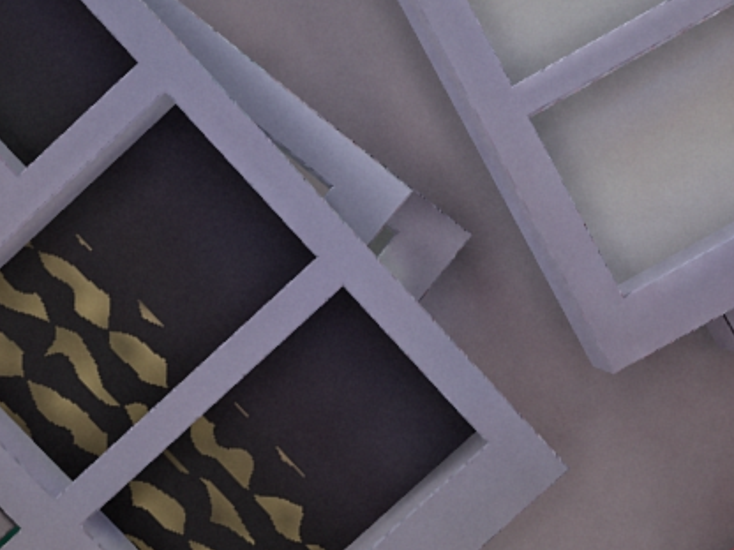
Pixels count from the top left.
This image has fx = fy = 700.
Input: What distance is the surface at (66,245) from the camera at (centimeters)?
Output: 18.6 centimeters
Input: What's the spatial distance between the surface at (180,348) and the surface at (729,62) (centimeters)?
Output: 17.7 centimeters
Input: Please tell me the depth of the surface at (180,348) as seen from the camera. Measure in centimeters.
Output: 18.8 centimeters
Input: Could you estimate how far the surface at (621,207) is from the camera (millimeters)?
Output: 210 millimeters
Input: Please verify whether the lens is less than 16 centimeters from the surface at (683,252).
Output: No
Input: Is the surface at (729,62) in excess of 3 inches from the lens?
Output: Yes
